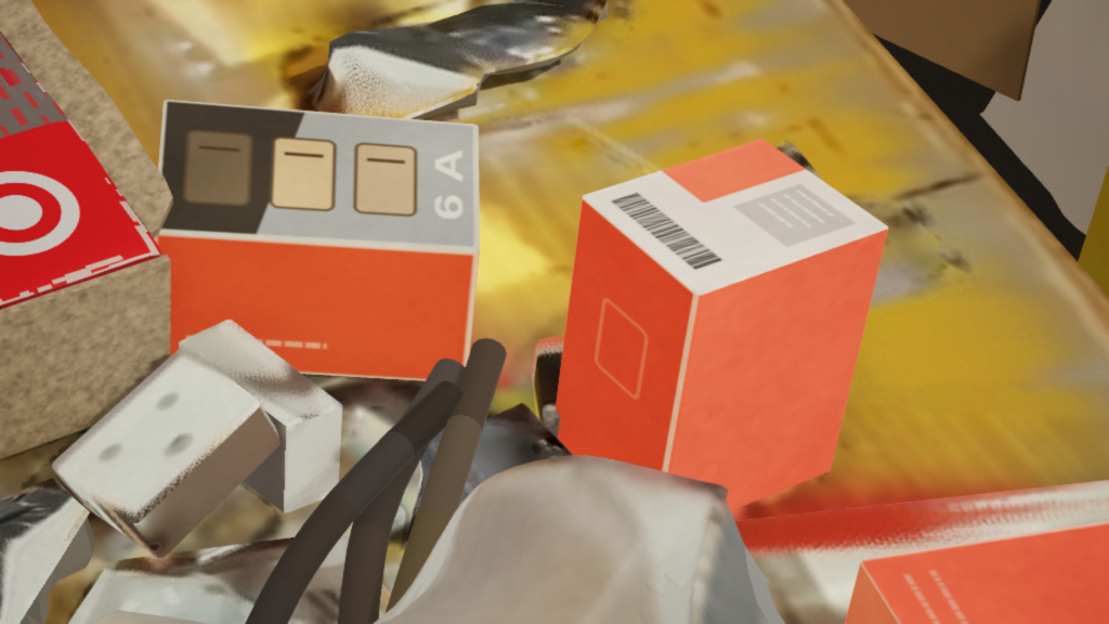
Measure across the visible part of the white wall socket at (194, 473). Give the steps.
Actual size ≈ 6.1 cm
Opposite edges: (128, 537), (300, 373)
Size in the image = √((300 - 128)² + (537 - 373)²) = 238 px
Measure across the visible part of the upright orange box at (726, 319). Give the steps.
Actual size ≈ 7.7 cm
Opposite edges: (572, 282), (858, 351)
Size in the image = √((858 - 572)² + (351 - 282)²) = 294 px
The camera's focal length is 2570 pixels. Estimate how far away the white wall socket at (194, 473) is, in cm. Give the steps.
Depth = focal length · actual size / size in the image = 2570 · 6.1 / 238 = 65.9 cm
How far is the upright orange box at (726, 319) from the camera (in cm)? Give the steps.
Depth = focal length · actual size / size in the image = 2570 · 7.7 / 294 = 67.3 cm
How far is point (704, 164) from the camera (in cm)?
65.0
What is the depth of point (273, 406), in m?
0.652
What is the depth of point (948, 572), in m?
0.599
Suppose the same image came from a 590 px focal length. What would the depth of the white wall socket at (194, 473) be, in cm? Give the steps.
Depth = focal length · actual size / size in the image = 590 · 6.1 / 238 = 15.1 cm
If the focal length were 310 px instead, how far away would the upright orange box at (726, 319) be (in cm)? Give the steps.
Depth = focal length · actual size / size in the image = 310 · 7.7 / 294 = 8.1 cm
